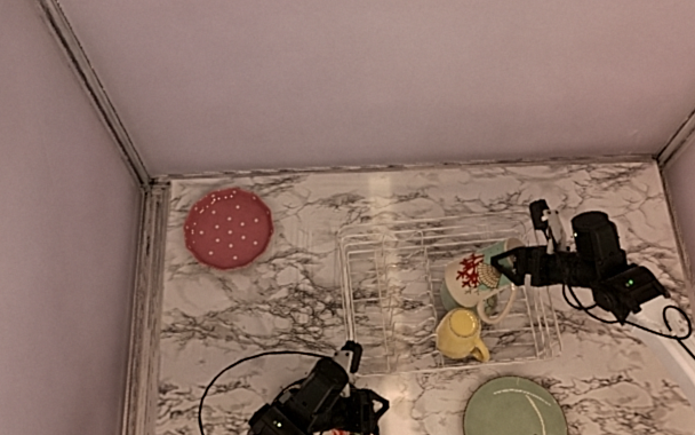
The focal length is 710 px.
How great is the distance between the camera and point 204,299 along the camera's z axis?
4.885 ft

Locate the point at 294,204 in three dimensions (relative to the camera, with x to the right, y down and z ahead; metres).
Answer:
(-0.119, -0.029, 1.583)

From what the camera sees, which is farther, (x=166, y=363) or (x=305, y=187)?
(x=305, y=187)

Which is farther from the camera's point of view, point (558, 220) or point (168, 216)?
point (168, 216)

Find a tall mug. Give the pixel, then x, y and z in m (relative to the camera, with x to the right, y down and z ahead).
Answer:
(466,290), at (0.217, 0.132, 1.288)

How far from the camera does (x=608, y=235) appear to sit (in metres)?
1.077

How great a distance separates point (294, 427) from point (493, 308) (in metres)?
0.558

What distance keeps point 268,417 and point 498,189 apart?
0.814m

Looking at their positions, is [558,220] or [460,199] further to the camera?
[460,199]

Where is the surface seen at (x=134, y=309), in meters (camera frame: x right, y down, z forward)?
(-0.460, 0.198, 1.523)

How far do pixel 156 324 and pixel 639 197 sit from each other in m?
1.102

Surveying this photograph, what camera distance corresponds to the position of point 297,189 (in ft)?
5.247

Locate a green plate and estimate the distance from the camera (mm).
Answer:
(506,421), 1376 mm

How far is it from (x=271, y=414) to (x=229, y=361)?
0.422 m

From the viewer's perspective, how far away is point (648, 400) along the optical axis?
1.401 meters

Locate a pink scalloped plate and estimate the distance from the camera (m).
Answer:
(225, 214), 1.566 m

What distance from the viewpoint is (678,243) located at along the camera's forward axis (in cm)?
158.8

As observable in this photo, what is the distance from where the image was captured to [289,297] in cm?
149.1

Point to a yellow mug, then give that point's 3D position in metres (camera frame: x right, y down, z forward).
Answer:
[466, 333], at (0.223, 0.217, 1.323)

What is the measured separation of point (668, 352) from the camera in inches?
39.37

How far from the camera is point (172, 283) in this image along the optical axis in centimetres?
150.4
